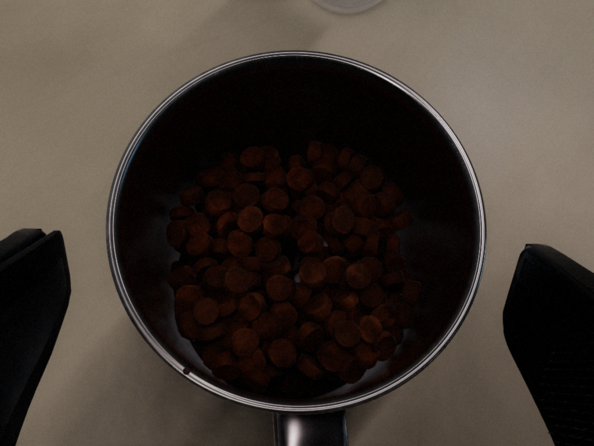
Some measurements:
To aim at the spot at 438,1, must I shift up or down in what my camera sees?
Up.
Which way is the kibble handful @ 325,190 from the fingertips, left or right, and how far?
1.0 cm right.
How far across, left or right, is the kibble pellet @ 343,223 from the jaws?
1.5 cm right.
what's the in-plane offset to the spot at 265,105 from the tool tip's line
0.7 cm left, 2.4 cm up.
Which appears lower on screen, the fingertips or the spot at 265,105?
The fingertips.
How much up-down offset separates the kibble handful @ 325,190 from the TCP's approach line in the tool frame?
0.1 cm up.
